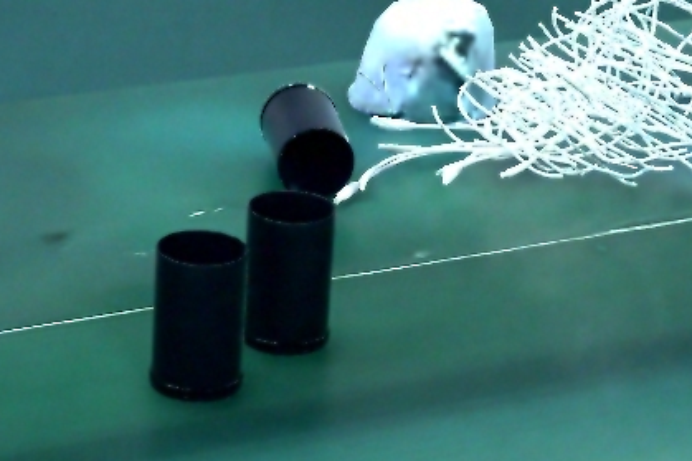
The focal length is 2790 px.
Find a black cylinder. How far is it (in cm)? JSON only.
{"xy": [296, 276], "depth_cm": 189.4}
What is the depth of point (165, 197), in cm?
216.7
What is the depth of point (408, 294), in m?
2.029
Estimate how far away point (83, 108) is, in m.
2.334
